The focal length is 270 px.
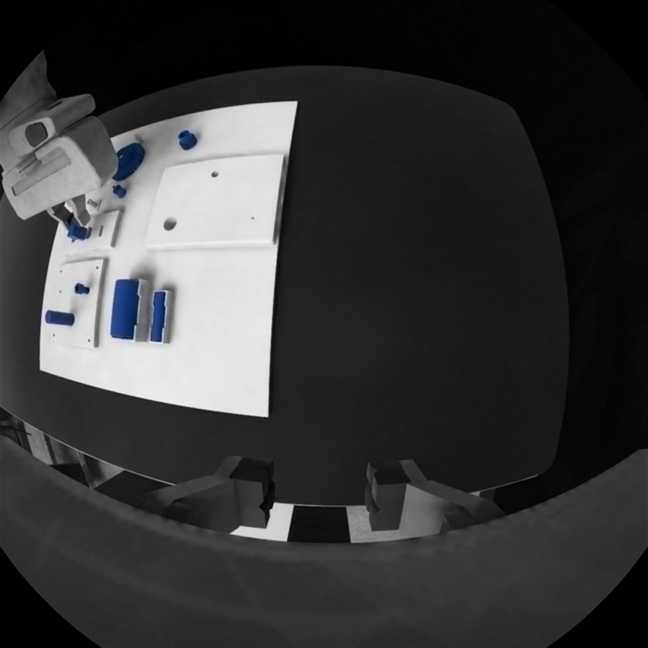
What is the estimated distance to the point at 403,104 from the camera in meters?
0.278

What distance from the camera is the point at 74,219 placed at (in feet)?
0.686

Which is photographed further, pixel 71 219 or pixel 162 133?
pixel 162 133

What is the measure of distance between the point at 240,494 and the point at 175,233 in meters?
0.265

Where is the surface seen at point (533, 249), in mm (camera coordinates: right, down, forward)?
(267, -95, 263)

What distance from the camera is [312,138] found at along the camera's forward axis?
0.273m

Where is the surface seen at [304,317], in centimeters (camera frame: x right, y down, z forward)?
(-1.8, -0.6, 25.7)

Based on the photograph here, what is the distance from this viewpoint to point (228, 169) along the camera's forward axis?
0.249 m

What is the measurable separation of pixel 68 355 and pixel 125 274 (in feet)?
0.495

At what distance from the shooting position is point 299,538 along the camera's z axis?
0.461 m

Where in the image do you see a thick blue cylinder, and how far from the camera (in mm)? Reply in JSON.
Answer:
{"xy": [123, 326], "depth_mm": 220}

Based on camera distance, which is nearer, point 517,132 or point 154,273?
point 154,273

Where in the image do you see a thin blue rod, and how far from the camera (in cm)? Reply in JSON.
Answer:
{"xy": [159, 319], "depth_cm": 23.7}

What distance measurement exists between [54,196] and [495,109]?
0.625 m

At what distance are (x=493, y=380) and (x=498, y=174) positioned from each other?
265mm

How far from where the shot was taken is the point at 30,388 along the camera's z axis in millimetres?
250

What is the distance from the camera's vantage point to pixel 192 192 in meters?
0.247

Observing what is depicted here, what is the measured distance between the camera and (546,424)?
0.247 meters

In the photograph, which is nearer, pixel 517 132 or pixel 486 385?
pixel 486 385
